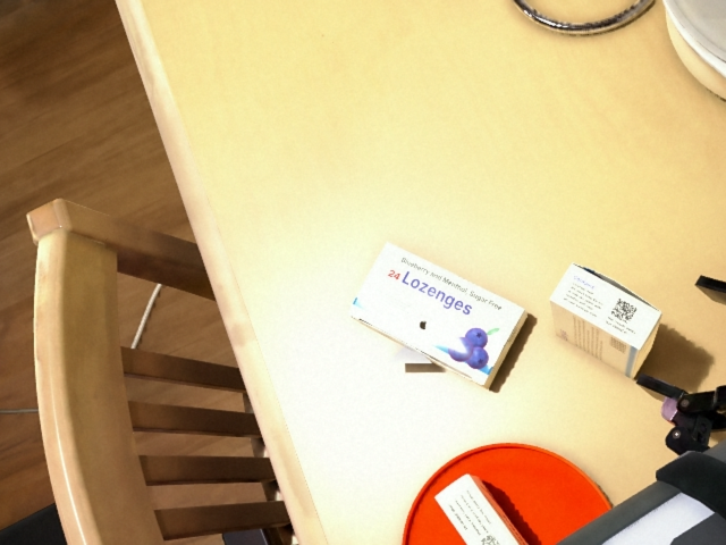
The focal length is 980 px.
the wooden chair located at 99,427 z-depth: 0.736 meters
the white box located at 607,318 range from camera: 0.615 meters
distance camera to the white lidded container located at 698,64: 0.716 meters
